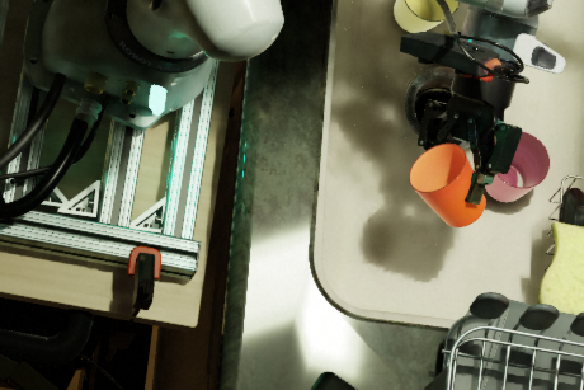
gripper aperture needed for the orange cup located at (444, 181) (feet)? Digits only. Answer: 0.2
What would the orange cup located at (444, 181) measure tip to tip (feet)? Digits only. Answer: 0.3
